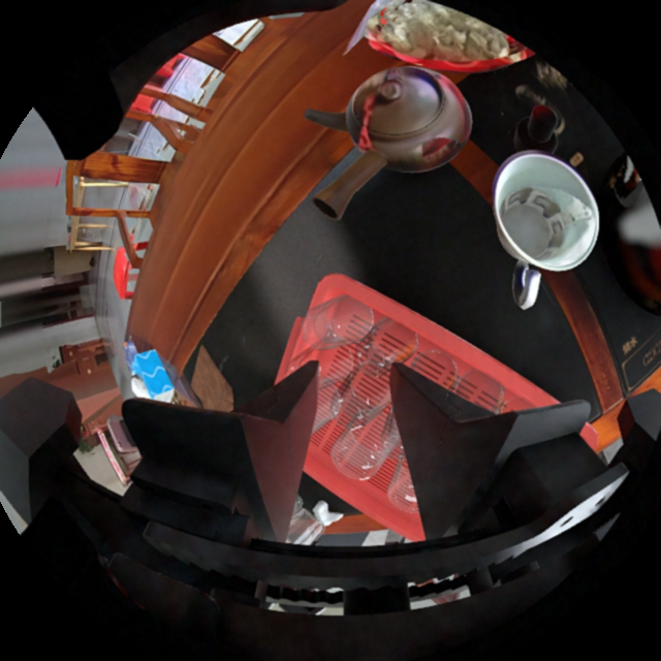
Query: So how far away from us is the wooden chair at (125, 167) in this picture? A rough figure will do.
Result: 30 inches
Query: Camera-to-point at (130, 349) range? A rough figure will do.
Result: 26 inches
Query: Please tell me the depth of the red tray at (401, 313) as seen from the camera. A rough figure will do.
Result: 8 inches
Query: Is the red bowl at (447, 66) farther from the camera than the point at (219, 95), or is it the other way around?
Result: The point at (219, 95)
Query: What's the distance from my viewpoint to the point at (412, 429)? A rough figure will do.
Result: 3 inches
